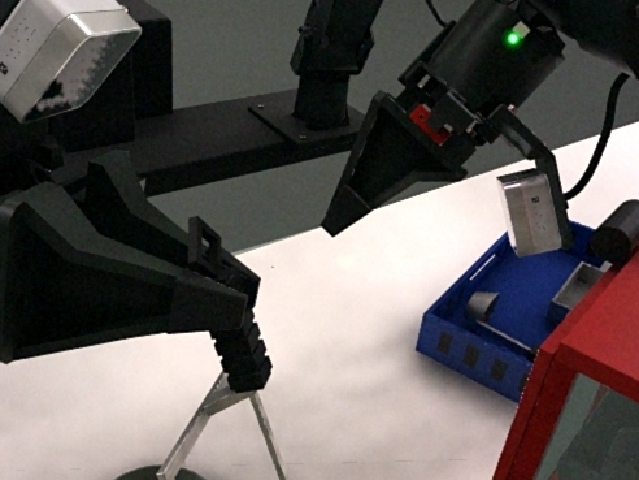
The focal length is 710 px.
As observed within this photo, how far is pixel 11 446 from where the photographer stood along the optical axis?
0.405 metres

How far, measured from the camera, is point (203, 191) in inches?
84.59

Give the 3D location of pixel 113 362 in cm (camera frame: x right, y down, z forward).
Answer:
(-13.9, 8.3, 47.2)

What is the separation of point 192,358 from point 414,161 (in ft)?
0.697

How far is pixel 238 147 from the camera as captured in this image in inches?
31.57

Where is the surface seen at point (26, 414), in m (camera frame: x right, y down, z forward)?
(-0.180, 0.107, 0.427)

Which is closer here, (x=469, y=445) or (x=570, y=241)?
(x=570, y=241)

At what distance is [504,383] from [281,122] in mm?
475

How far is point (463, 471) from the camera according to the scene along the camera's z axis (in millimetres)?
426

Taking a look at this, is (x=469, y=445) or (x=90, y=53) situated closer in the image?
(x=90, y=53)

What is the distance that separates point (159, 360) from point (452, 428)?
0.655 ft

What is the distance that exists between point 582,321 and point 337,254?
37.3 cm

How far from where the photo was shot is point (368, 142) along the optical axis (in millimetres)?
381

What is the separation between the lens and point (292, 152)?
841 mm

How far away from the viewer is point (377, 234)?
639 millimetres

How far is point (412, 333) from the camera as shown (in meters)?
0.528

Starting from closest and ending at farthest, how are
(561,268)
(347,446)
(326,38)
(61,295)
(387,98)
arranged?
(61,295), (387,98), (347,446), (561,268), (326,38)
